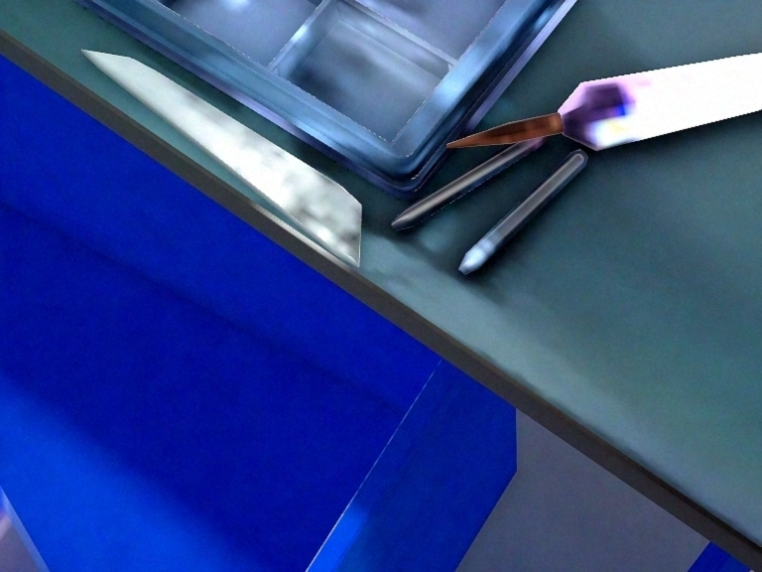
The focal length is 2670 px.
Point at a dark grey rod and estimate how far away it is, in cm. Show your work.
Position in the image: (526, 209)
Edges: (460, 273), (585, 152)
Size in the image = sqrt((585 - 460)**2 + (273 - 152)**2) = 174 px
Physical size ~ 8.5 cm
Distance from the camera = focal length * physical size / size in the image = 2670 * 8.5 / 174 = 130.4 cm
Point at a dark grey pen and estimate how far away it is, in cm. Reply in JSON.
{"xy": [444, 200], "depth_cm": 125.6}
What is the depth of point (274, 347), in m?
2.070
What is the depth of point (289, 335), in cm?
203.7
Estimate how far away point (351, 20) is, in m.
1.292
